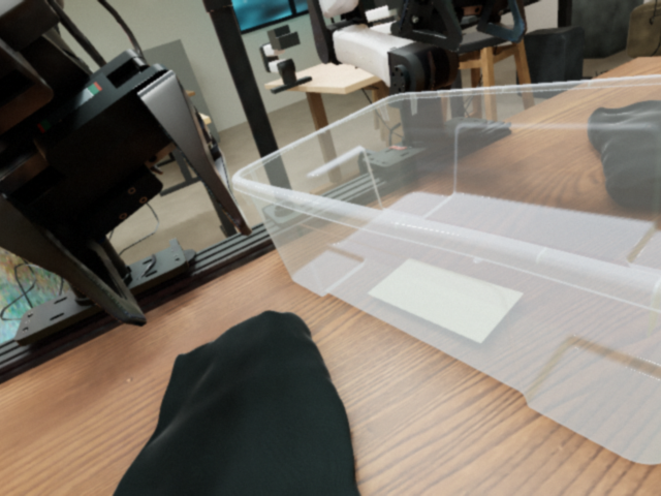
what depth is the clear plastic container at pixel (499, 196) at Answer: It's 47.5 centimetres away.
what depth is the surface at (240, 365) at Answer: It's 31.1 centimetres away.
what depth is the surface at (521, 445) at Answer: It's 24.3 centimetres away.
what depth is the surface at (280, 377) at Answer: It's 28.7 centimetres away.
what depth is the surface at (38, 426) at Answer: It's 36.0 centimetres away.
what depth is the surface at (59, 262) at Answer: It's 16.7 centimetres away.
Could you tell me how far apart the clear plastic container at pixel (499, 196) and the surface at (280, 377) really are? Answer: roughly 34.0 centimetres
Farther one, the surface at (183, 419) or the surface at (205, 351)? Answer: It's the surface at (205, 351).
